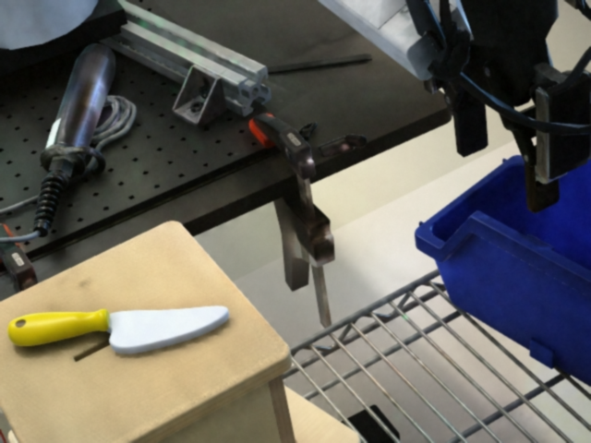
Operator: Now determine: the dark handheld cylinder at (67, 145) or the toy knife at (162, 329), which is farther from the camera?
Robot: dark handheld cylinder
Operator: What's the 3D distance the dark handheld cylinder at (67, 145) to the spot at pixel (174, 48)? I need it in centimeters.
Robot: 16.6
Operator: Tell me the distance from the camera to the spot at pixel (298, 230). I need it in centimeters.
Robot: 107.4
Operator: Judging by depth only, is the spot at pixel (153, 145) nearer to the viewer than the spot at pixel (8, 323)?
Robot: No.
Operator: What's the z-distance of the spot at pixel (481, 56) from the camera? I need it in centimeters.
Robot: 68.6
